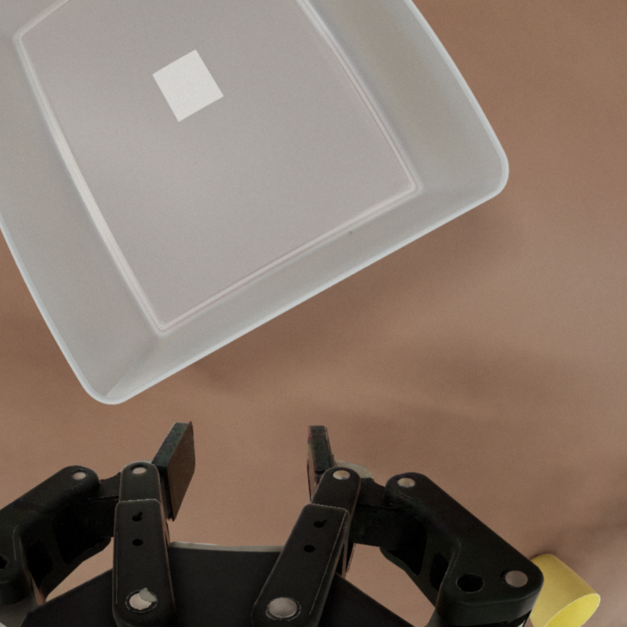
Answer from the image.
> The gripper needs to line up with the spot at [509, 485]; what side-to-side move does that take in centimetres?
right: 22.2 centimetres
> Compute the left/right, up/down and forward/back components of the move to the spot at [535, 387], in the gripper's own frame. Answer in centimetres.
right: 22.9 centimetres; down: 3.2 centimetres; forward: 13.3 centimetres
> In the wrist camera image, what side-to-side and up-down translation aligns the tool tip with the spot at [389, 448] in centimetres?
right: 9.7 centimetres; down: 7.6 centimetres
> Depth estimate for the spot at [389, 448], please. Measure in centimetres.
31.0 centimetres
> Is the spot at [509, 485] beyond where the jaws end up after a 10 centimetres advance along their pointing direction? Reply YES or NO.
YES
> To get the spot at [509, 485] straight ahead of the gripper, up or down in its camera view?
down
